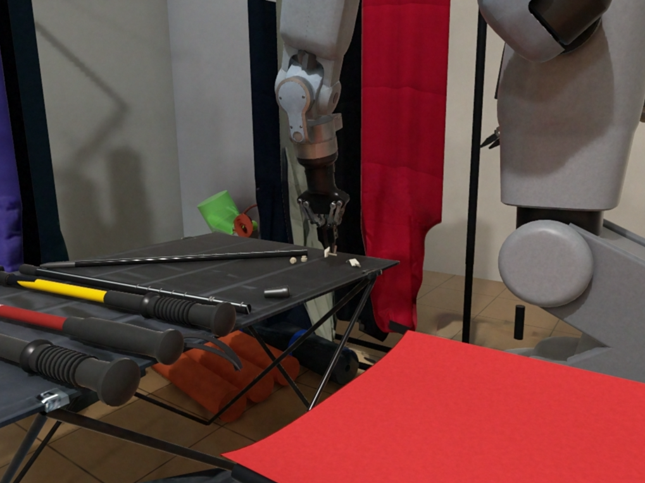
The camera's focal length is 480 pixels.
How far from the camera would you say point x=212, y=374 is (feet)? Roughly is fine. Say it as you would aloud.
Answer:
five feet
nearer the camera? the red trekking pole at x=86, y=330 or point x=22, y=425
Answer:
the red trekking pole at x=86, y=330
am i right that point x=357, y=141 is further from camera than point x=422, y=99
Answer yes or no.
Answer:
yes
